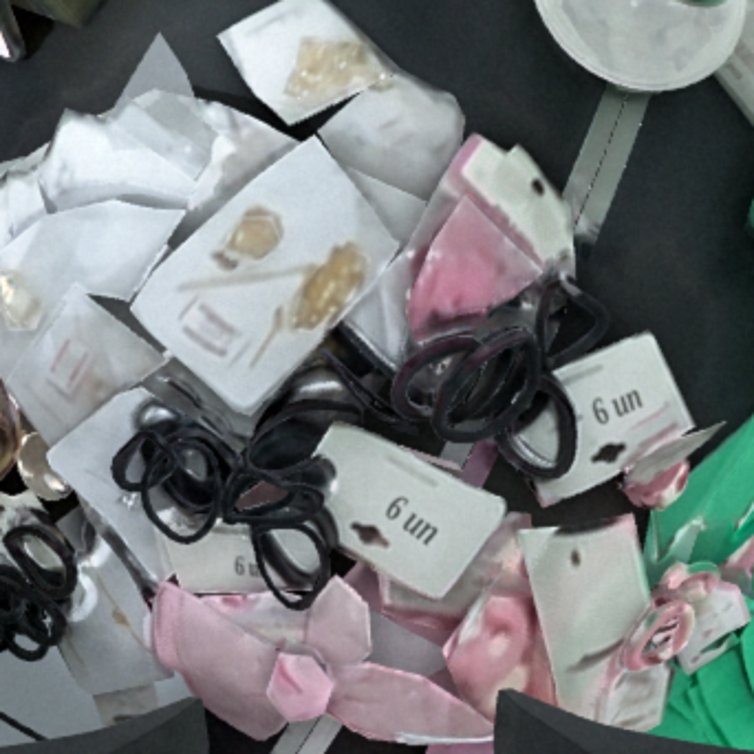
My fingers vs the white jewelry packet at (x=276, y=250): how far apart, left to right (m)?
Something like 0.027 m to the left.
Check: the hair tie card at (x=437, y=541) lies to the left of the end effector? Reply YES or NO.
NO
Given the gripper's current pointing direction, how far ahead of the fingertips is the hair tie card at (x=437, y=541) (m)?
0.087 m.
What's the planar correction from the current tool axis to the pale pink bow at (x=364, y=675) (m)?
The alignment correction needed for the pale pink bow at (x=364, y=675) in the gripper's own frame is 0.003 m to the right and 0.041 m down.
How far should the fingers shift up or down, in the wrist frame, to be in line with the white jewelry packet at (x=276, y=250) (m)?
Approximately 0.105 m up.
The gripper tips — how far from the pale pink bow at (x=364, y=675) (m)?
The pale pink bow at (x=364, y=675) is 0.094 m away.
